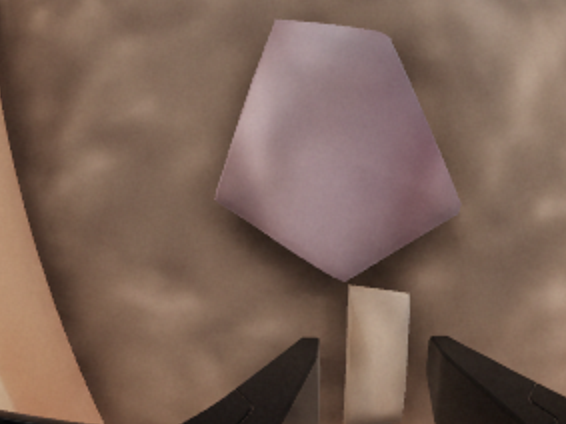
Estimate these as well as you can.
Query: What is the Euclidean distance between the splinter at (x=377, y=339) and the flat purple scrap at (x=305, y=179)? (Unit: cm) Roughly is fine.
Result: Estimated: 4 cm.
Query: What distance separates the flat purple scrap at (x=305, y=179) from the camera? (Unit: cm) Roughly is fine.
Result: The camera is 9 cm from the flat purple scrap at (x=305, y=179).
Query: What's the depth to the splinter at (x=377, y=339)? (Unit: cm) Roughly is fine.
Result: It's about 10 cm away.
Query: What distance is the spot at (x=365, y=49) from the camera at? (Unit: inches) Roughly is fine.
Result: Estimated at 3 in.
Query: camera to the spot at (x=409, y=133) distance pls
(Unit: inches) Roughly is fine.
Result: Looks like 3 in.
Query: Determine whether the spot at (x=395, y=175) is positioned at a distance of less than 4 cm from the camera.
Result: No.
